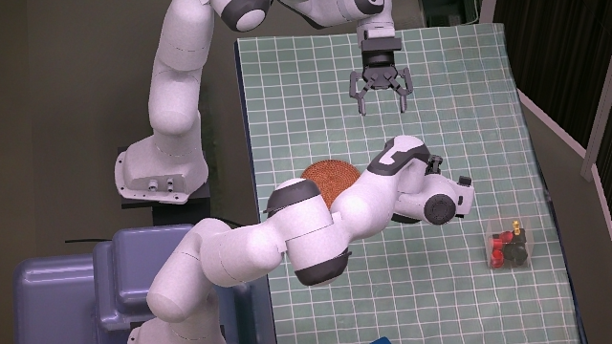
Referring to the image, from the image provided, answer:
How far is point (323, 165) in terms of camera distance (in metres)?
4.399

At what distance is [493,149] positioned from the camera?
445.3cm

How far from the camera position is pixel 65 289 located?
459.4 centimetres

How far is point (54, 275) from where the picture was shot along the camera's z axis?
460.5 cm

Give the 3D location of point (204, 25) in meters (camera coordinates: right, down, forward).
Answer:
(-0.218, -0.314, 3.865)

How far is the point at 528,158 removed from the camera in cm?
444.0

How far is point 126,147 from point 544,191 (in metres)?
1.019

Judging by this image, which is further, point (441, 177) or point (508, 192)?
point (508, 192)

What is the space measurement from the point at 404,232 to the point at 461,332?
298 mm

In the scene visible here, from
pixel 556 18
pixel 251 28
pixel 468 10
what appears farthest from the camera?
pixel 468 10

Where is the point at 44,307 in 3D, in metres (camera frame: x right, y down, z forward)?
(-0.659, 0.341, 4.560)

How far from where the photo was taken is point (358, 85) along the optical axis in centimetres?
455.9

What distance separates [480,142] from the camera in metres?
4.464

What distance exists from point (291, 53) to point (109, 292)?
817 mm

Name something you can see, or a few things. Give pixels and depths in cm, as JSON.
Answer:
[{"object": "clear box", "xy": [512, 247], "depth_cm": 417.0}]

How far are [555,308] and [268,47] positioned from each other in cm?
102.3

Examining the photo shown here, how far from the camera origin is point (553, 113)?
5.331 metres

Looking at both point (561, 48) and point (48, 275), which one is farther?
point (561, 48)
